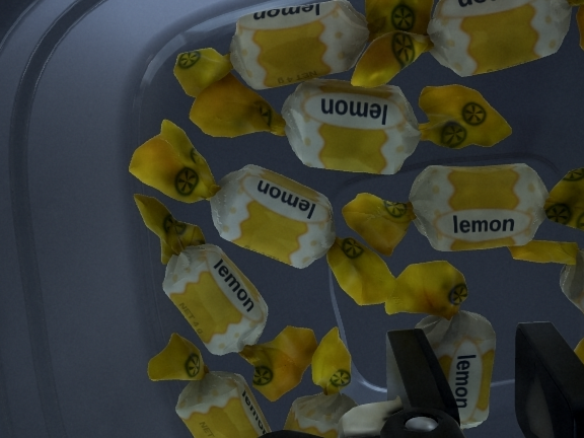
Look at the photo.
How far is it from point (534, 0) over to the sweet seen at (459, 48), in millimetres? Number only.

15

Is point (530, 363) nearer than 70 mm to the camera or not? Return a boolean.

false

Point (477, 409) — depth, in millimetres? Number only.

172

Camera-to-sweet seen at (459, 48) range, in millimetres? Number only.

151

